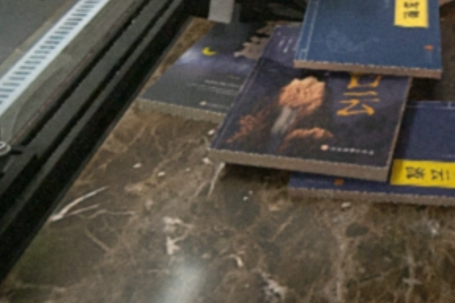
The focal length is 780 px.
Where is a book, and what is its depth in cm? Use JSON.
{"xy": [281, 131], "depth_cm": 63.2}
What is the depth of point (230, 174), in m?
0.63
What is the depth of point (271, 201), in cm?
60.1
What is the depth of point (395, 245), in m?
0.55
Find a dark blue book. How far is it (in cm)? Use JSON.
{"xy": [430, 136], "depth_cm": 63.3}
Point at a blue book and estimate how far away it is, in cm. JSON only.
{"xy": [389, 40], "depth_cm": 71.6}
